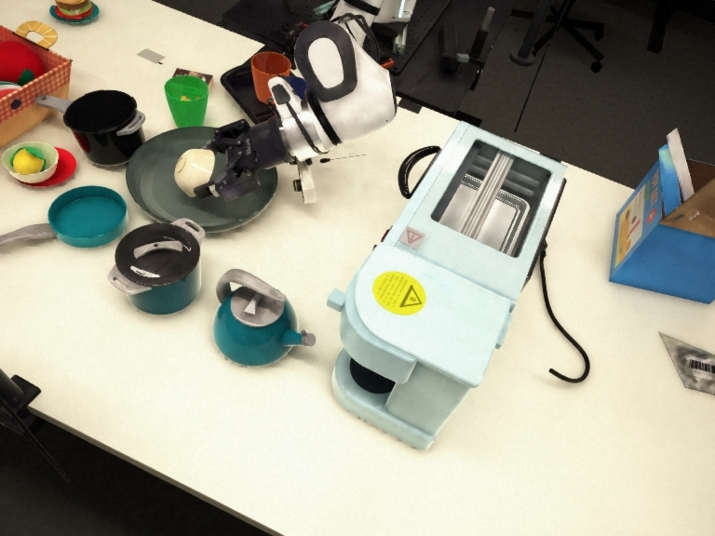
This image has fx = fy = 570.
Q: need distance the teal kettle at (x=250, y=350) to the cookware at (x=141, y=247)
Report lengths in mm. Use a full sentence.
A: As the crow flies, the teal kettle at (x=250, y=350) to the cookware at (x=141, y=247) is 206mm.
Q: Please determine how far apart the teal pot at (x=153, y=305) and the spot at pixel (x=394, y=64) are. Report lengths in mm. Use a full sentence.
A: The estimated distance from the spot at pixel (x=394, y=64) to the teal pot at (x=153, y=305) is 821mm.
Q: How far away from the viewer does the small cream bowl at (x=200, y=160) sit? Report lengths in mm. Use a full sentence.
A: The small cream bowl at (x=200, y=160) is at a depth of 889mm.
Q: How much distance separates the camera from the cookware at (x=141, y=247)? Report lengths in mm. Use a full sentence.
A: The cookware at (x=141, y=247) sits 778mm from the camera.
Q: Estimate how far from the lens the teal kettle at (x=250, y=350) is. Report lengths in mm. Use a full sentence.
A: The image puts the teal kettle at (x=250, y=350) at a depth of 769mm.
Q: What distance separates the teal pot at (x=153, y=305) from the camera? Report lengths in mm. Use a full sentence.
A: From the lens, the teal pot at (x=153, y=305) is about 800mm away.
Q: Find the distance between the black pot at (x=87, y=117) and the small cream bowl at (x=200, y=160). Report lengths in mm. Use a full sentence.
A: The vector from the black pot at (x=87, y=117) to the small cream bowl at (x=200, y=160) has a length of 265mm.
